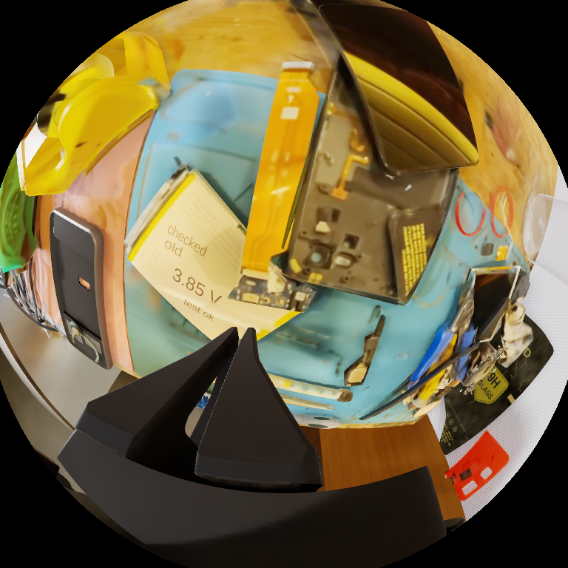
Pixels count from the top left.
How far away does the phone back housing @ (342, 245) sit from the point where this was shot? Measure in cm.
9 cm.
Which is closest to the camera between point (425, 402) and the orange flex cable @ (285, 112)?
The orange flex cable @ (285, 112).
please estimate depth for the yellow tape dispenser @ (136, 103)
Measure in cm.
5 cm.
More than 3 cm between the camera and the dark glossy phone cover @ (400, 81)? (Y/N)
Y.
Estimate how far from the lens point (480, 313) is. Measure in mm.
110 mm.
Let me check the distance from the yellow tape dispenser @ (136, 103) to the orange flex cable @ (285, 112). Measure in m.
0.07 m.
